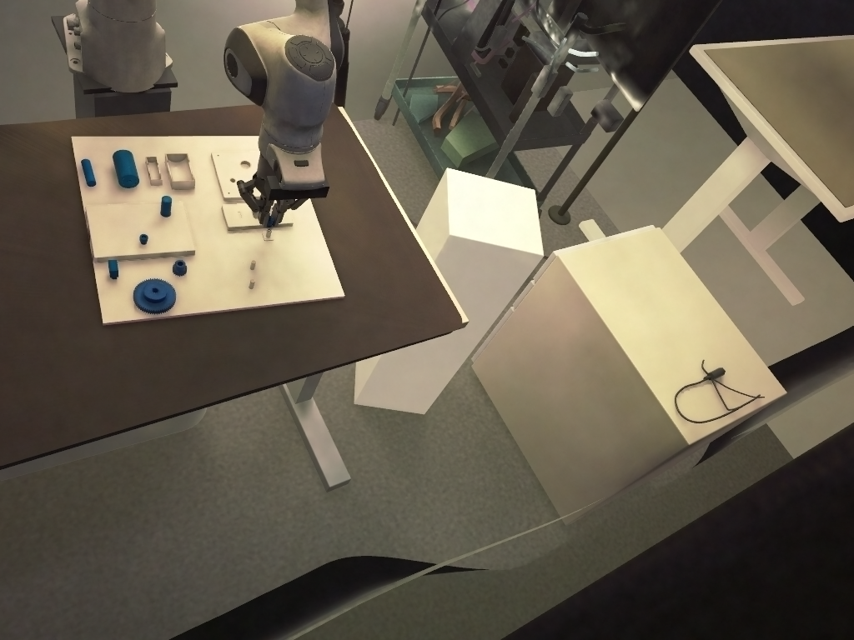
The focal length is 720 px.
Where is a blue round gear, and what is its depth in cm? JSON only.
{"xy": [146, 299], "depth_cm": 109.2}
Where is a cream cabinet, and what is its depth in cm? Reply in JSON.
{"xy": [623, 344], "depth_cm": 172.6}
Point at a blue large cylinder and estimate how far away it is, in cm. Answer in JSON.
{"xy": [120, 158], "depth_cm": 119.6}
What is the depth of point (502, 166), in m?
2.759
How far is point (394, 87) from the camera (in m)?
2.728
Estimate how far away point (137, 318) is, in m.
1.082
